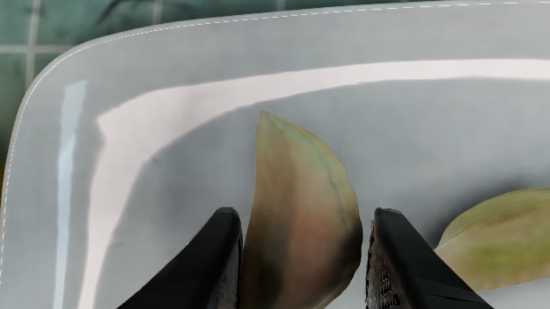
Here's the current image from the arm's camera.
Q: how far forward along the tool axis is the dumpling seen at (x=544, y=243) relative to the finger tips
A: 18 millimetres
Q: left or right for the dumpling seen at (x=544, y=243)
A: right
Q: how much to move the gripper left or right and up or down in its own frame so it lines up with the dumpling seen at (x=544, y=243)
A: 62 millimetres right, then 13 millimetres down
